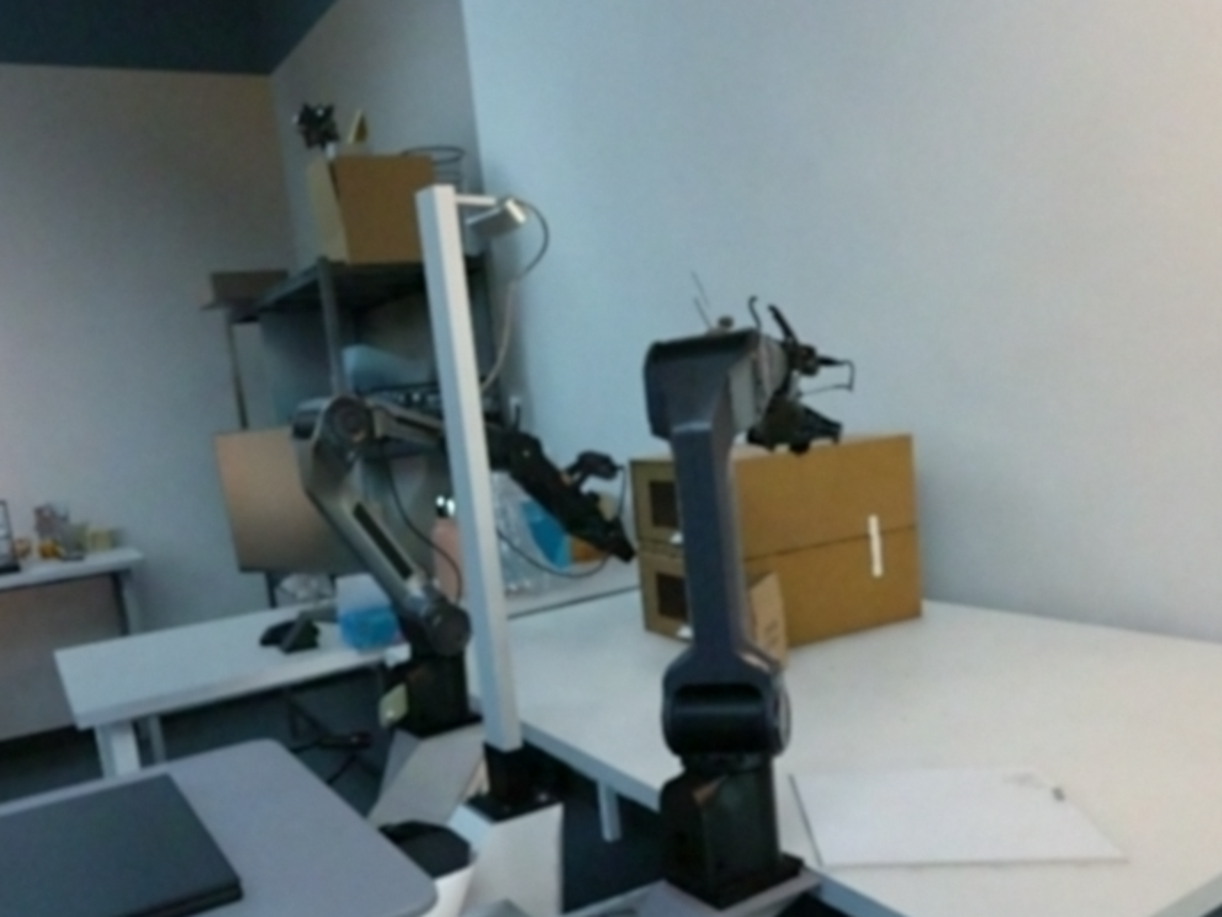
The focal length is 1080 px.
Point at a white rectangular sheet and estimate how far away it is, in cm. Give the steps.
Position in the image: (951, 834)
Edges: (803, 820), (1085, 814)
Apparent span = √((1085 − 803)² + (820 − 814)²) = 282 px
Physical span ≈ 23.7 cm
Depth = focal length × physical span / apparent span = 1080 × 23.7 / 282 = 90.8 cm
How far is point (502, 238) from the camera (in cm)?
282.4
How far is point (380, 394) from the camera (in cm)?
270.8
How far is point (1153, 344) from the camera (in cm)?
138.8
